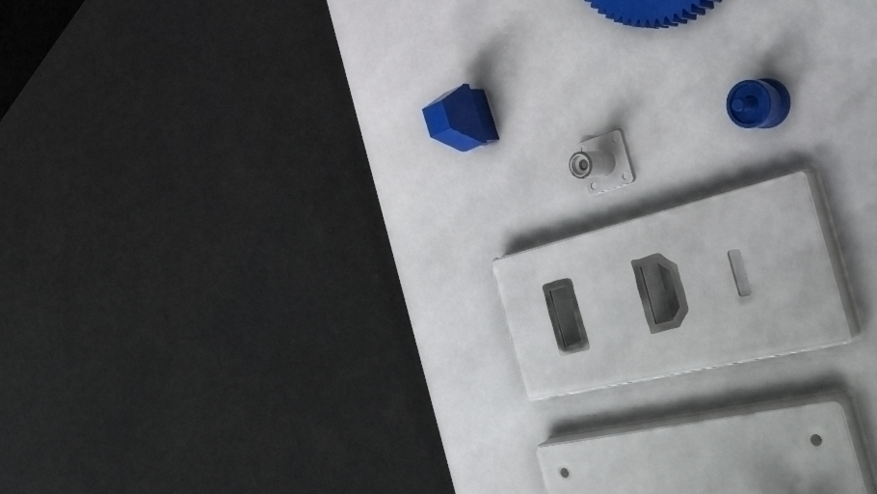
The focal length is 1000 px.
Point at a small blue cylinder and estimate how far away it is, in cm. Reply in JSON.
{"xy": [772, 107], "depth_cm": 27.8}
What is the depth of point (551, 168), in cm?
33.6
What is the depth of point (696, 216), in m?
0.300
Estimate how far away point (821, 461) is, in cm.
28.7
